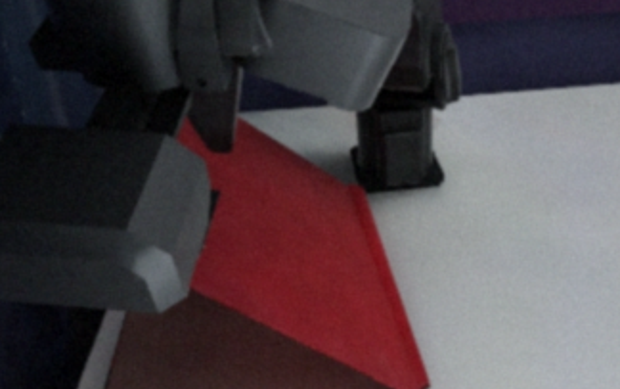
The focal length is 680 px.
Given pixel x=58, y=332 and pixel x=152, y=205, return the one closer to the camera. pixel x=152, y=205
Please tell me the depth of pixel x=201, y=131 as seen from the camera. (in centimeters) 31.5
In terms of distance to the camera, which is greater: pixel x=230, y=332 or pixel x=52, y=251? pixel x=230, y=332
